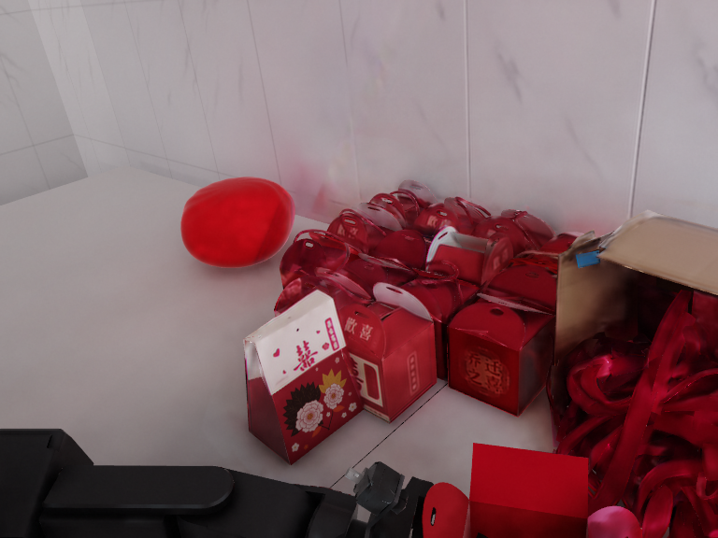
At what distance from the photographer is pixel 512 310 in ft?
2.207

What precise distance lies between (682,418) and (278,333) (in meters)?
0.390

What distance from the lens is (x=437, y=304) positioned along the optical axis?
730mm

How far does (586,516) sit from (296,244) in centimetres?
55.0

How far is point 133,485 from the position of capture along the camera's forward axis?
487 mm

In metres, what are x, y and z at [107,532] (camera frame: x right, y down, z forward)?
(-0.202, 0.211, 0.474)

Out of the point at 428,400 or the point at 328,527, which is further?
the point at 428,400

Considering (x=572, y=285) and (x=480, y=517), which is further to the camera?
(x=572, y=285)

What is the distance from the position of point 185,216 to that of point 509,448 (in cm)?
76.9

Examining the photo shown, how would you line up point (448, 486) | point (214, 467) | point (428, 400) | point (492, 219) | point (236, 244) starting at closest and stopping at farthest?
point (448, 486)
point (214, 467)
point (428, 400)
point (492, 219)
point (236, 244)

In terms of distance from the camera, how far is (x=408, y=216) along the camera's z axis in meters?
0.996

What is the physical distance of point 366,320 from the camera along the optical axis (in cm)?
67.3

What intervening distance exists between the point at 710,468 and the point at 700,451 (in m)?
0.053

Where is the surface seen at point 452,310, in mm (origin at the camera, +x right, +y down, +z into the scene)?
(112, 50, 715)

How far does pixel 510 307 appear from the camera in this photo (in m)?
0.677

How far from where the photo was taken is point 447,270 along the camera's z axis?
800mm

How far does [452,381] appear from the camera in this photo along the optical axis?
28.62 inches
